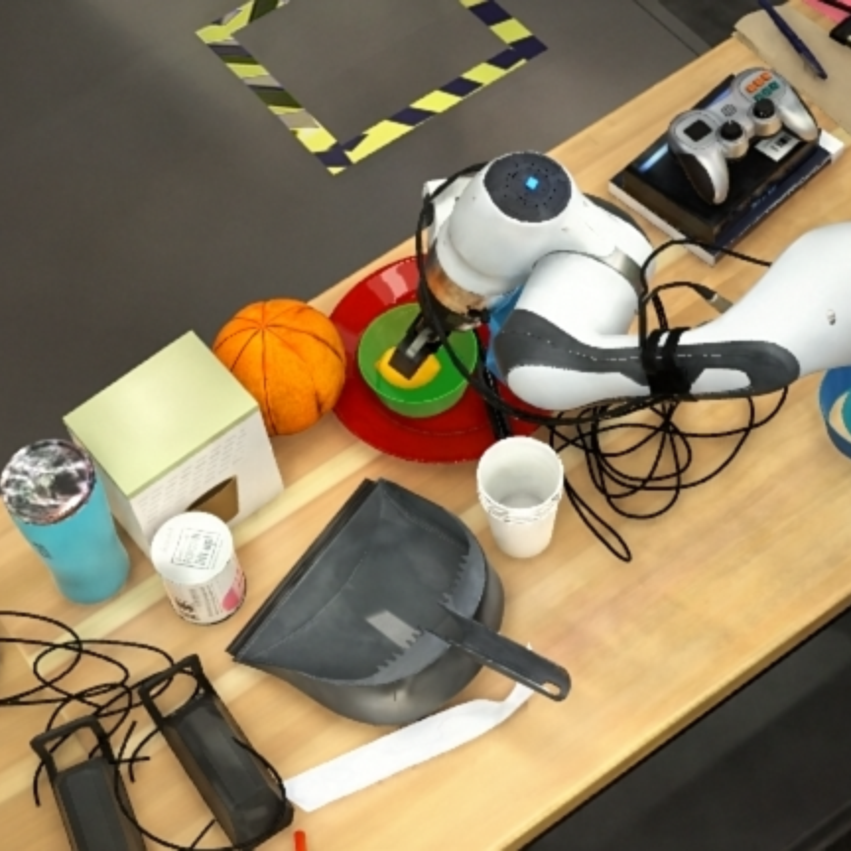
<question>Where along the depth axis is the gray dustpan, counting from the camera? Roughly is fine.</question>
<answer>About 6 feet.</answer>
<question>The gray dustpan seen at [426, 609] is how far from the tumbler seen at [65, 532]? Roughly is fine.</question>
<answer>About 1 foot.</answer>
